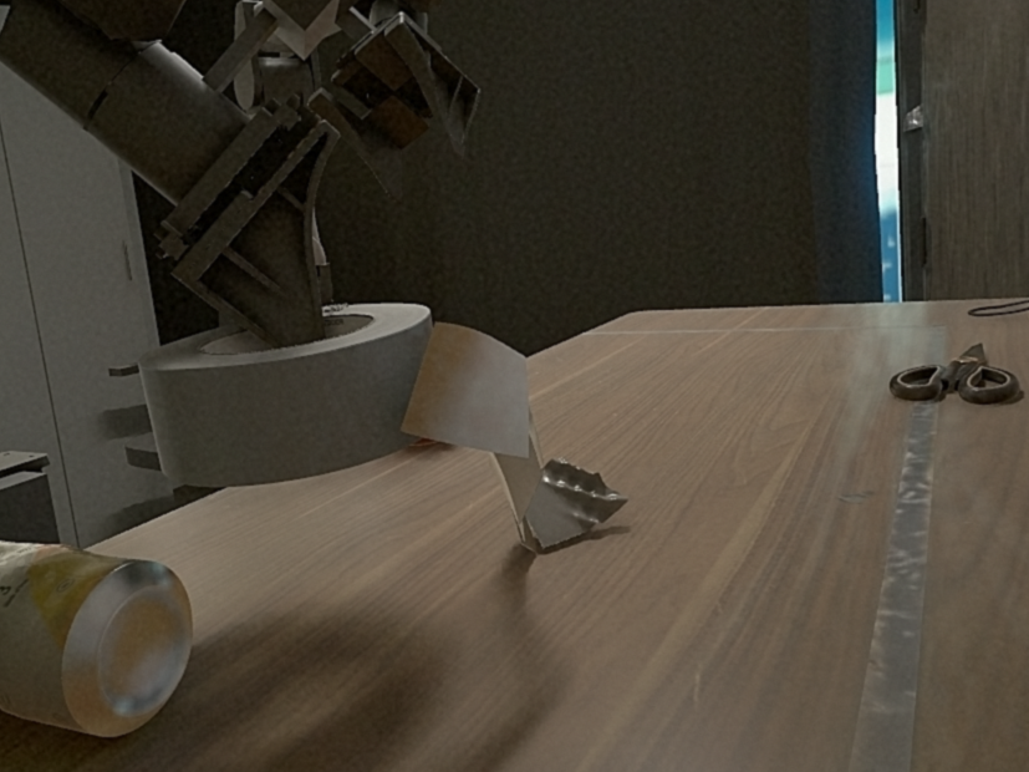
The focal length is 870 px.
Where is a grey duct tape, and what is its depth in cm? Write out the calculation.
Position in the image: (248, 402)
Endpoints: (138, 363), (538, 440)
Apparent size = √((538 - 138)² + (440 - 363)²) = 407 px
True size ≈ 17.2 cm
Distance from the camera = focal length · true size / apparent size = 870 · 17.2 / 407 = 36.8 cm
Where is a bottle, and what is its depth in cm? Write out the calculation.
Position in the image: (133, 616)
Endpoints: (7, 712), (38, 544)
Apparent size = √((38 - 7)² + (712 - 544)²) = 171 px
True size ≈ 6.7 cm
Distance from the camera = focal length · true size / apparent size = 870 · 6.7 / 171 = 34.1 cm
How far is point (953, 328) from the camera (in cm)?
100.3
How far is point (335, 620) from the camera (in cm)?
42.2
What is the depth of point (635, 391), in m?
0.849
